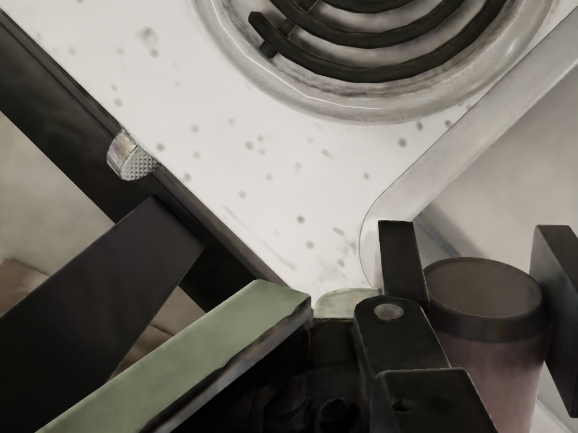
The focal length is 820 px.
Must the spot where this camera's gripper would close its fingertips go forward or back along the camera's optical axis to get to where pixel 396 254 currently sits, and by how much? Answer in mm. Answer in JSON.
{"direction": "back", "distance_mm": 19}

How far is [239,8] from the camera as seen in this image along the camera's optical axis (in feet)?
0.948

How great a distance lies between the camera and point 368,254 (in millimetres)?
310

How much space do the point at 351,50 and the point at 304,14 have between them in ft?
0.077

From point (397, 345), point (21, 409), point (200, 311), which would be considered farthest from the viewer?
point (200, 311)

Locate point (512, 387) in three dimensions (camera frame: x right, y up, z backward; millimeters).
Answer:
(41, -31, -150)

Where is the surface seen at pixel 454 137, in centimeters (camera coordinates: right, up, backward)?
(6.0, 2.9, -29.8)

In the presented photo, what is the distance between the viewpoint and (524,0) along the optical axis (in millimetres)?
275

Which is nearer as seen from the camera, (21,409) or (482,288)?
(482,288)

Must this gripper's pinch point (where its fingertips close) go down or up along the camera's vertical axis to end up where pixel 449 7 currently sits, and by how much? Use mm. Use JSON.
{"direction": "up", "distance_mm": 78}

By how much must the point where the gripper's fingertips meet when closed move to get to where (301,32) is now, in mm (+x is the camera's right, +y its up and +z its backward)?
(-33, 74, -121)

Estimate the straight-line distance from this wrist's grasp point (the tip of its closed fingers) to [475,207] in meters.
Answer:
0.209

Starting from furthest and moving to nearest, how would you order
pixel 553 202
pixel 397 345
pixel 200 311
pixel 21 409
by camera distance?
pixel 200 311 → pixel 21 409 → pixel 553 202 → pixel 397 345

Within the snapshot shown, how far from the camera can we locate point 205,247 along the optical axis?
0.847m

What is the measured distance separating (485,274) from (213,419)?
7.6 centimetres

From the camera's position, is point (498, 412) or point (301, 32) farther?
point (301, 32)

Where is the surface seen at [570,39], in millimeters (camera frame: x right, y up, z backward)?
(99, 62, -287)

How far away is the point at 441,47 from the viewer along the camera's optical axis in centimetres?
27.4

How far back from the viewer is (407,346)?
0.114 metres

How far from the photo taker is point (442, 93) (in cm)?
28.4

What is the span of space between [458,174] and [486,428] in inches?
8.58

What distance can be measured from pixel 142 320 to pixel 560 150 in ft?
1.200

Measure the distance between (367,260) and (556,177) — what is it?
0.363ft

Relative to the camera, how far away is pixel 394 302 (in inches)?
4.95

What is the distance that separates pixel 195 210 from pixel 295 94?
23.02 inches

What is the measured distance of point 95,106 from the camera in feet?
2.882

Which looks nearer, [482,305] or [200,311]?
[482,305]
